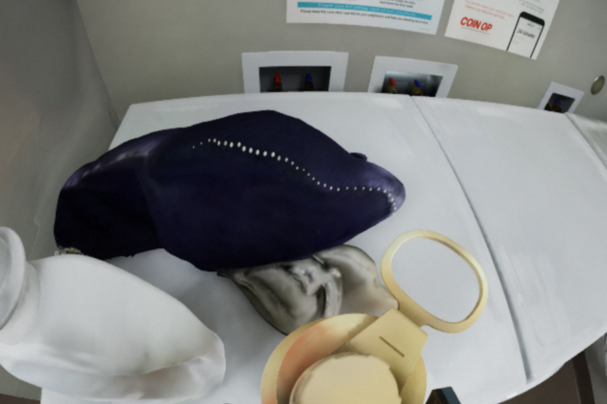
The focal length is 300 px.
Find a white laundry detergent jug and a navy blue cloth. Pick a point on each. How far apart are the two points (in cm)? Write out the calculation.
White laundry detergent jug: at (133, 333), depth: about 14.4 cm
Navy blue cloth: at (133, 191), depth: about 33.9 cm
Offset across the image: about 12.7 cm
Depth offset = 33.9 - 14.4 = 19.5 cm
Straight-line distance = sqrt(offset across the image^2 + depth offset^2) = sqrt(12.7^2 + 19.5^2) = 23.3 cm
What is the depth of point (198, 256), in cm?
34.6
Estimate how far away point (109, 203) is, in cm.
36.3
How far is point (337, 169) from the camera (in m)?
0.362
